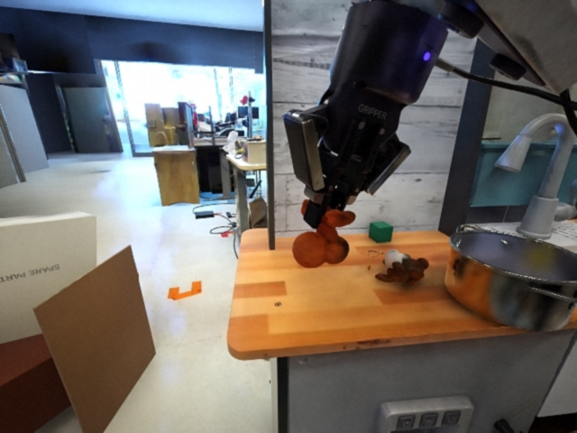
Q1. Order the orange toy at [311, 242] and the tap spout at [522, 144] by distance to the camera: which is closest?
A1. The orange toy is closest.

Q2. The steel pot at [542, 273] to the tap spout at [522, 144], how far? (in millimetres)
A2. They're about 232 mm apart.

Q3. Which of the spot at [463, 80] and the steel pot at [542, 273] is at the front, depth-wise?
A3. It looks like the steel pot at [542, 273] is nearer.

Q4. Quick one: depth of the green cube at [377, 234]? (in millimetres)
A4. Roughly 445 mm.

